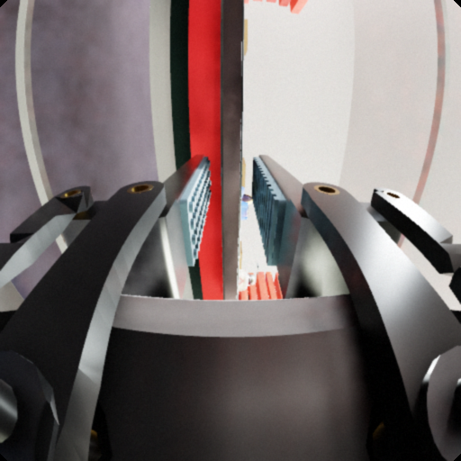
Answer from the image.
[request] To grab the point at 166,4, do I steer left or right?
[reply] left
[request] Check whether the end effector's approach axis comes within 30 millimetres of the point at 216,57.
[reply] no
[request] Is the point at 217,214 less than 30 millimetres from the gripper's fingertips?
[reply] no
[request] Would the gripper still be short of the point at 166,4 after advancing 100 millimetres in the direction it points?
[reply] yes
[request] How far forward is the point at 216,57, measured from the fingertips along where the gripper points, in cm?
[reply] 2.9
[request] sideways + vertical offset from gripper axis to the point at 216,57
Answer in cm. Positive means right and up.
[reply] [-0.9, 6.9]
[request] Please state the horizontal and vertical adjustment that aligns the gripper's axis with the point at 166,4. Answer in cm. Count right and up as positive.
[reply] [-7.3, 18.0]
